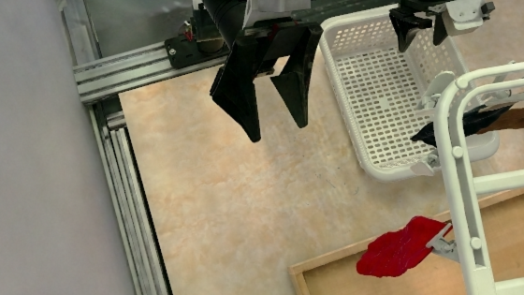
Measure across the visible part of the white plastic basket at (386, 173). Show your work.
Actual size ≈ 27.3 cm
Edges: (340, 108), (465, 64)
Size in pixels = √((465 − 340)² + (108 − 64)²) = 133 px
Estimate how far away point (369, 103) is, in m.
0.884
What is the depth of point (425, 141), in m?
0.623
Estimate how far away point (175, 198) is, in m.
0.817
